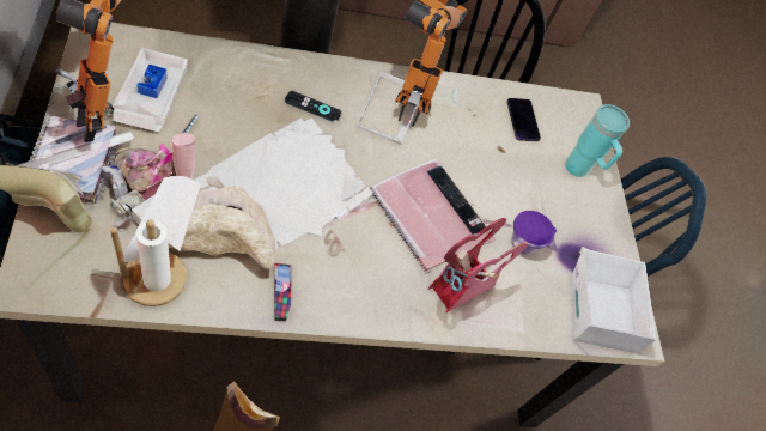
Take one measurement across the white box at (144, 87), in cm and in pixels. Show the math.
Real size ≈ 13.7 cm
Edge pixels: (125, 79), (173, 100)
Size in pixels = √((173 − 125)² + (100 − 79)²) = 52 px
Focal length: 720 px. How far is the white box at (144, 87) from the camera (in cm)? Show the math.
Distance = focal length × real size / size in pixels = 720 × 13.7 / 52 = 189.7 cm
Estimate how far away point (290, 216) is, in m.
1.818
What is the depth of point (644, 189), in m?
2.162
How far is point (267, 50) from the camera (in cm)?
210.0
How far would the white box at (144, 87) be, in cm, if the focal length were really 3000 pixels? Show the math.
Distance = focal length × real size / size in pixels = 3000 × 13.7 / 52 = 790.4 cm
